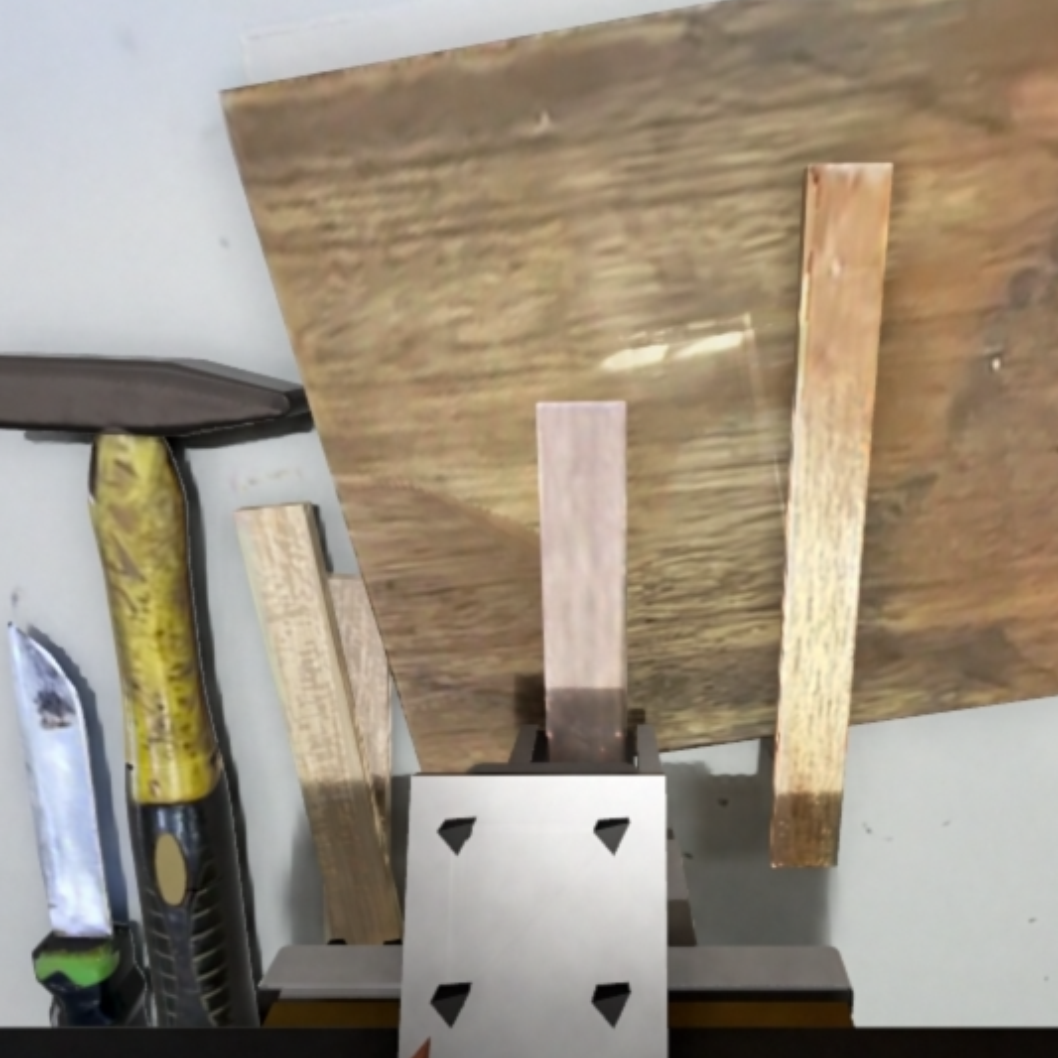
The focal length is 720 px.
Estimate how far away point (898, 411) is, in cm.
19.3
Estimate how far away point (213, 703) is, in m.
0.241
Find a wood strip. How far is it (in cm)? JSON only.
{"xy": [814, 719], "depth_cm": 21.1}
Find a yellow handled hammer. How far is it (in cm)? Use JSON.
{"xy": [197, 922], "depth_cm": 23.5}
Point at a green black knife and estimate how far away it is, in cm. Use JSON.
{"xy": [100, 949], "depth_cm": 24.7}
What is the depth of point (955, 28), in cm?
17.0
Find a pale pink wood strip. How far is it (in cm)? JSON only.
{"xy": [584, 656], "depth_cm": 16.9}
